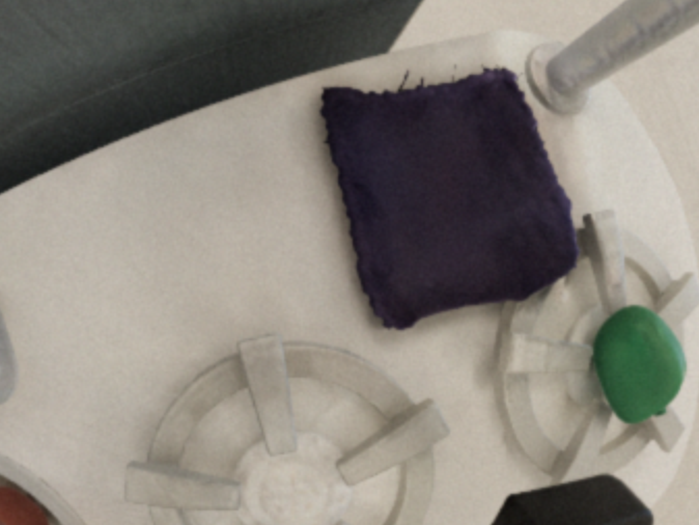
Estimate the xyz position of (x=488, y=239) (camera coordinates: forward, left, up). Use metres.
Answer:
(0.210, -0.062, 0.011)

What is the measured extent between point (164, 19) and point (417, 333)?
19.2 cm

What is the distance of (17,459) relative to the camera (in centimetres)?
17.7

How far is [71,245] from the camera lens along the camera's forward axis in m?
0.189

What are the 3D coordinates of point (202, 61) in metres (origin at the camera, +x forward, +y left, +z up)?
(0.273, 0.085, 0.127)

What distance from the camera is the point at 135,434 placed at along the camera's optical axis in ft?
0.621

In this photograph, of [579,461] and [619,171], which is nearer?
[579,461]

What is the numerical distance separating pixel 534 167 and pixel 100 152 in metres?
0.201

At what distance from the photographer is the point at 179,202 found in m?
0.199

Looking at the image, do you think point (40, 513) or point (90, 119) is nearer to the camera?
point (40, 513)

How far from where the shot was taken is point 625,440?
0.227 meters

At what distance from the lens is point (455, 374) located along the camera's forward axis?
0.715ft

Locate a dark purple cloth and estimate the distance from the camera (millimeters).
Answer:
[420,212], 209 millimeters

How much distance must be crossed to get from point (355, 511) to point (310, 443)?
0.045 metres

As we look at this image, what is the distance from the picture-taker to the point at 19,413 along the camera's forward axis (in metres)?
0.179

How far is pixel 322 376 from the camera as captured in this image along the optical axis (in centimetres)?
19.6

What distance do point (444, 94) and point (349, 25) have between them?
0.128m

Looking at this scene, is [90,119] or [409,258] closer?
[409,258]
